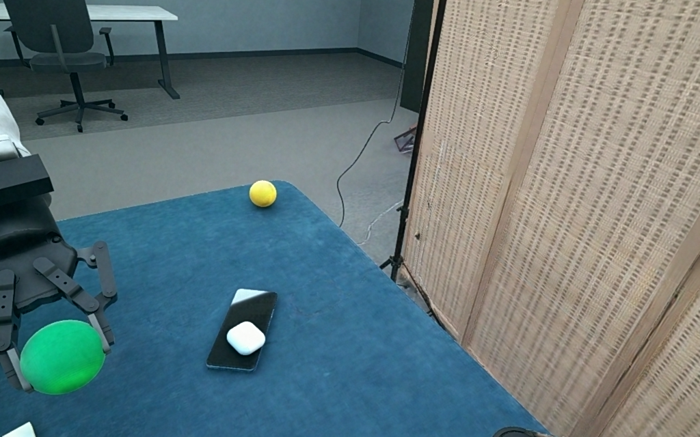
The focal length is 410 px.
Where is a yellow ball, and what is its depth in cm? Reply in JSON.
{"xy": [264, 188], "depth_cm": 95.4}
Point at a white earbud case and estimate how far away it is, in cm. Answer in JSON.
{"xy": [253, 339], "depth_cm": 61.1}
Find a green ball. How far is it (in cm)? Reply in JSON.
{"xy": [78, 360], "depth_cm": 34.4}
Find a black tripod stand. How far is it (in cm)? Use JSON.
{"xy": [396, 259], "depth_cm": 138.4}
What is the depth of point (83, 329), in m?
0.36
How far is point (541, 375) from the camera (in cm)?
122.3
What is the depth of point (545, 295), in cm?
115.7
